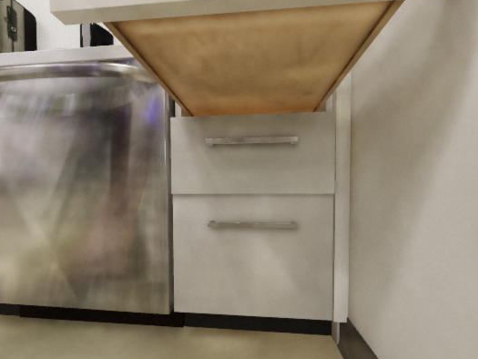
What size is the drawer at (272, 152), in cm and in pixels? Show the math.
Actual size ≈ 44.6 cm
Edges: (171, 152), (335, 152)
Size in the image = 335 - 171 = 164 px
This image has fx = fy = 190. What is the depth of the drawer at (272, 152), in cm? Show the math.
Distance = focal length × actual size / size in the image = 190 × 44.6 / 164 = 51.7 cm
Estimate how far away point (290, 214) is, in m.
0.532
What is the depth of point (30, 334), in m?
0.617
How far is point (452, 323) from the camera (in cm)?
24.3
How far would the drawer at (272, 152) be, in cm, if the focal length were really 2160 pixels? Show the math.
Distance = focal length × actual size / size in the image = 2160 × 44.6 / 164 = 587.4 cm
